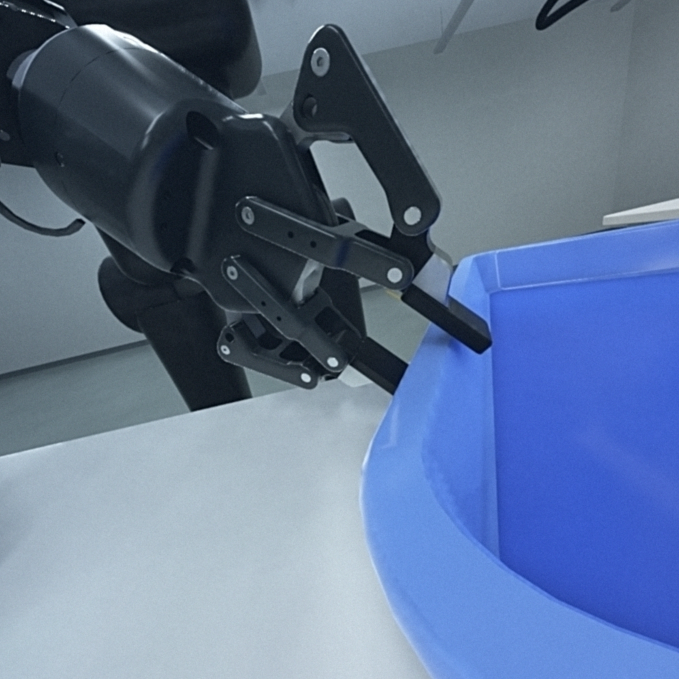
the spot at 143,81 depth (from camera) - 8.3 cm
3D dist the spot at 143,81 to the spot at 262,248 - 5.8 cm
the spot at 677,243 distance from the spot at 245,624 - 40.4 cm
distance from camera to the spot at 322,445 - 13.6 cm
excess range of the spot at 262,248 relative to the spot at 413,230 - 2.4 cm
the spot at 677,243 z distance from camera - 23.5 cm
camera-to-spot at 245,624 distance - 7.5 cm
the spot at 195,566 camera distance - 9.3 cm
